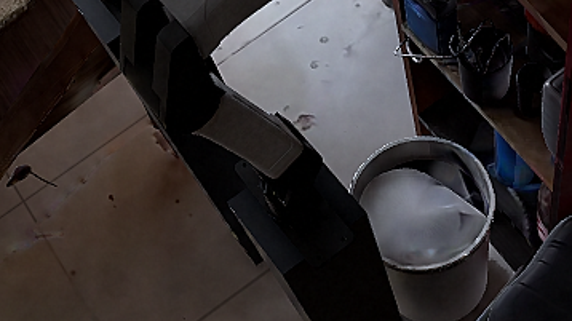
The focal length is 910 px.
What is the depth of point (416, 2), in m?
1.573
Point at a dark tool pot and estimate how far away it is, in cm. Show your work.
Position in the image: (494, 82)
Edges: (459, 70), (512, 53)
Span in the image = √((512 - 459)² + (70 - 53)²) = 56 px
Actual span ≈ 10.1 cm
Depth = focal length · actual span / span in the image = 910 · 10.1 / 56 = 164.1 cm
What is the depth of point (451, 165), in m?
1.877
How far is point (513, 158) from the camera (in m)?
1.789
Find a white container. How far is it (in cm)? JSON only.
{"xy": [456, 281], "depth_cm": 185.7}
